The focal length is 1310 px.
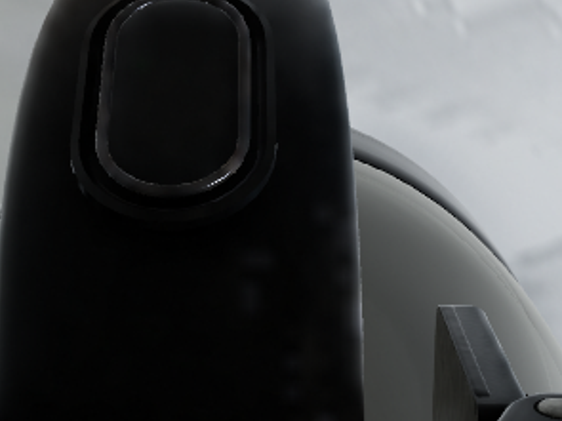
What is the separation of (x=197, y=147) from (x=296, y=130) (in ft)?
0.041

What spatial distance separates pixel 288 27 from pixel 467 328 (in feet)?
0.145

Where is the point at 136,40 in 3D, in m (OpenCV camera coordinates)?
(-0.017, -0.020, 0.152)

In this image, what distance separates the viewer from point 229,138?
0.466 feet

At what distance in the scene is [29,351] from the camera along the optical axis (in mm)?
137

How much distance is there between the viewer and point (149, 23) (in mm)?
154

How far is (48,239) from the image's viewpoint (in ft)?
0.460

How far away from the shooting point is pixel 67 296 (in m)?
0.138

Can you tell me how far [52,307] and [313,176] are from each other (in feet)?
0.104

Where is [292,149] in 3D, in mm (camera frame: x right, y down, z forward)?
(1, -7, 145)

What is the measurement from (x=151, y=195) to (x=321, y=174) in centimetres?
2.0

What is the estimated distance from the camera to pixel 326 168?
0.146 m

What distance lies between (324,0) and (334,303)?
5.1 centimetres

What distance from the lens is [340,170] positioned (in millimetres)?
148

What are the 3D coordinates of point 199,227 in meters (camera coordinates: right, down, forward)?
(-0.009, 0.002, 0.140)

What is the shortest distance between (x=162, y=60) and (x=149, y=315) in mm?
31

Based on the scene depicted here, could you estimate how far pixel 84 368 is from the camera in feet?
0.443

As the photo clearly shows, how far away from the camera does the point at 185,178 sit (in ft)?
0.454
